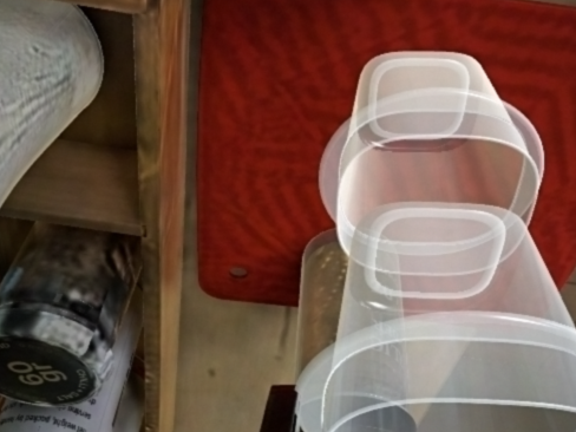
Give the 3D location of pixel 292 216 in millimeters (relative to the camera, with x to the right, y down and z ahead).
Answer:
(2, 0, 299)

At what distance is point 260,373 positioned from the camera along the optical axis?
405mm

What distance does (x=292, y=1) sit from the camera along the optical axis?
223mm

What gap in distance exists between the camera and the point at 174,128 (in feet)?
0.773

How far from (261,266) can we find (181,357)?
0.109 m

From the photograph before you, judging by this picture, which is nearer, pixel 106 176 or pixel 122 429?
pixel 106 176

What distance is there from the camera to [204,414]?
1.469 ft

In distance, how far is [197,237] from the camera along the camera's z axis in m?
0.314

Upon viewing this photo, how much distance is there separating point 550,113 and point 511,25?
4.5 cm

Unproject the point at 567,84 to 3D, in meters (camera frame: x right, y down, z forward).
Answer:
(0.107, -0.050, 0.239)

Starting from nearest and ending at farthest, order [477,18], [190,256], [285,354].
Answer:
[477,18]
[190,256]
[285,354]

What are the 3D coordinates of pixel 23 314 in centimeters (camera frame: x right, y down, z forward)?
(-9.3, 3.5, 22.5)

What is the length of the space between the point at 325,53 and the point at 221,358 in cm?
22.5

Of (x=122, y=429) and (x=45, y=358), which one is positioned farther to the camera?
(x=122, y=429)

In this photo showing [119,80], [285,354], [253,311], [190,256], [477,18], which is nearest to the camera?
[477,18]

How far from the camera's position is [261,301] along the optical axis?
347 millimetres

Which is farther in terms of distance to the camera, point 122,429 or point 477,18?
point 122,429

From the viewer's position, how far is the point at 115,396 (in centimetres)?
29.5

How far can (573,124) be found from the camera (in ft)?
0.827

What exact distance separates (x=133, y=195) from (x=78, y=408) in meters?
0.098

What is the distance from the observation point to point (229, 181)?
28.6 cm

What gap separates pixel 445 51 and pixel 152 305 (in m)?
0.159

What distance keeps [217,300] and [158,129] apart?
0.543ft
